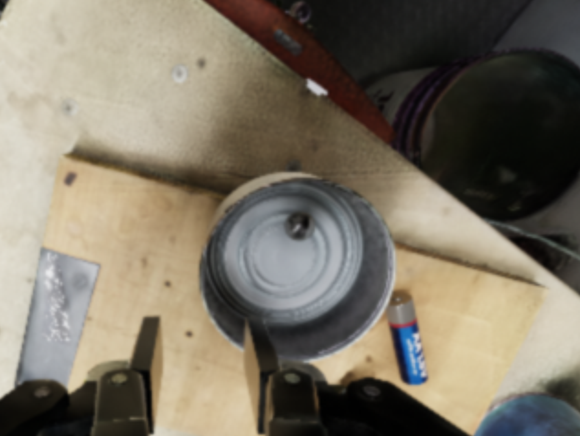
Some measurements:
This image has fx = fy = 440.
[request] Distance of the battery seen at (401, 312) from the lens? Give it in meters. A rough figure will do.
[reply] 0.23 meters
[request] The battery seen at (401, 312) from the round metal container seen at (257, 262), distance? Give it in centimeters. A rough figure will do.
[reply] 8 centimeters
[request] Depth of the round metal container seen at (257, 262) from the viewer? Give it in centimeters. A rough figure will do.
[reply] 22 centimeters
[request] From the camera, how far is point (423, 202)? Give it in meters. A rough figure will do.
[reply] 0.26 meters
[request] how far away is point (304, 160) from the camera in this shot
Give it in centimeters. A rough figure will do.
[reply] 24 centimeters
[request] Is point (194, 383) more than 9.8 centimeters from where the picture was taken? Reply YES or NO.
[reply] YES
